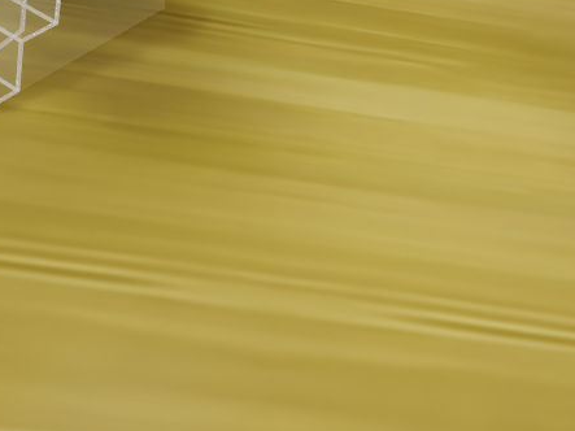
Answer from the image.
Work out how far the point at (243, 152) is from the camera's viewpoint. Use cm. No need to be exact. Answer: 28
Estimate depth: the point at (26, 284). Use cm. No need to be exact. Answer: 23
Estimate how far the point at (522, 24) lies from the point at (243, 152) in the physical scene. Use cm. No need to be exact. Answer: 18
